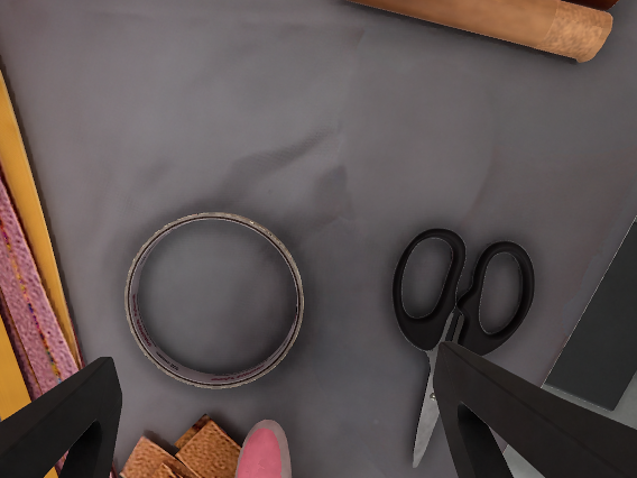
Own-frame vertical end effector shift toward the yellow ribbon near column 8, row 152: Up.
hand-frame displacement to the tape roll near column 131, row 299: 63 millimeters to the left, 40 millimeters down, 93 millimeters forward.
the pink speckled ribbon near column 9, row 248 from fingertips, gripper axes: 118 millimeters to the left, 20 millimeters down, 106 millimeters forward.
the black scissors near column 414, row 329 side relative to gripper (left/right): Right.
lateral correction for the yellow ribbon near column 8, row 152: Left.
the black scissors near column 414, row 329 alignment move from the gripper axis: 65 millimeters to the right, 52 millimeters down.
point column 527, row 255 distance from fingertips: 148 millimeters.
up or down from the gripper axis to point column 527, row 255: Down.
